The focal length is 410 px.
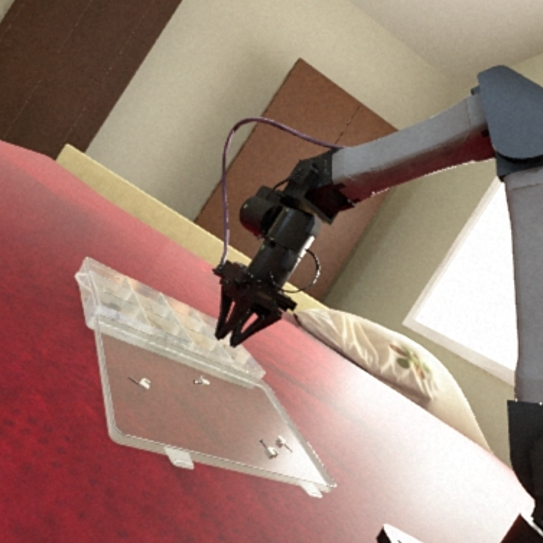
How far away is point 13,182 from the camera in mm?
774

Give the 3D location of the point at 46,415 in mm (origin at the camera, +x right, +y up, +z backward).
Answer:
(-143, -86, -255)

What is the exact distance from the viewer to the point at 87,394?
0.301m

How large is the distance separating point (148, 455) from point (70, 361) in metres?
0.103

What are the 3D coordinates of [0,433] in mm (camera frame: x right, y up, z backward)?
(-148, -84, -219)

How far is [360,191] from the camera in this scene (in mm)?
525

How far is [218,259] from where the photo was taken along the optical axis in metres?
1.654

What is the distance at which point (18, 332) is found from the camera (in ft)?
1.032

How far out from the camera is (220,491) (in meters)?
0.302

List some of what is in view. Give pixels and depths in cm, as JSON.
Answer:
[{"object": "clear organizer box", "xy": [189, 410], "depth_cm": 36.7}]

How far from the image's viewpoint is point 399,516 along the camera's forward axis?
1.547ft

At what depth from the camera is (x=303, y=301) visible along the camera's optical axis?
69.27 inches

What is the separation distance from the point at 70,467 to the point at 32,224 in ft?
1.619

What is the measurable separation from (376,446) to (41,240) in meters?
0.587
